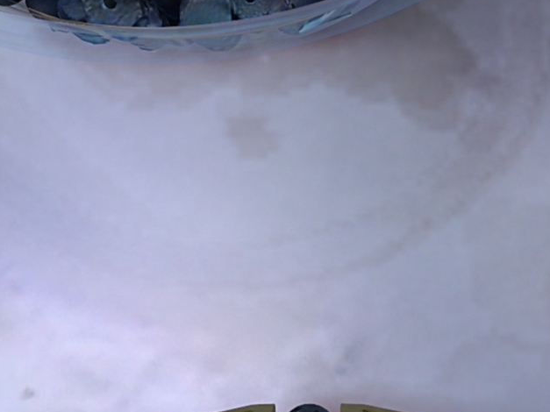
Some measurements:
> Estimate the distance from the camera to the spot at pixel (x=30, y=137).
Approx. 0.12 m
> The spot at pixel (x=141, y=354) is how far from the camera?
Approx. 0.10 m
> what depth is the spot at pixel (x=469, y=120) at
Approx. 0.10 m
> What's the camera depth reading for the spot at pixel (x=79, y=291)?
Approx. 0.10 m
